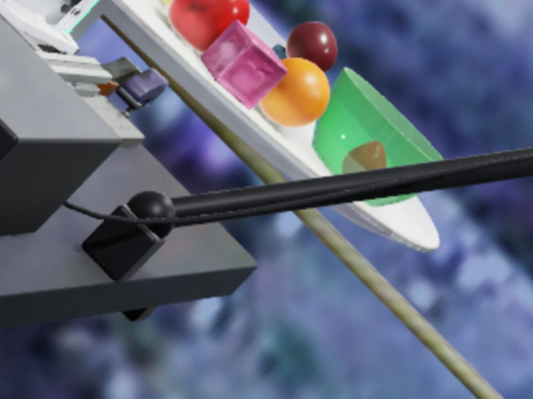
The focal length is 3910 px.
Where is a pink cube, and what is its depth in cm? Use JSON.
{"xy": [251, 78], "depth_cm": 376.5}
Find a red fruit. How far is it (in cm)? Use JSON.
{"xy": [198, 9], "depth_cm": 379.2}
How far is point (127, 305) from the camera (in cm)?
308.7
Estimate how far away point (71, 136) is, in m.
2.660
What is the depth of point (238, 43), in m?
3.769
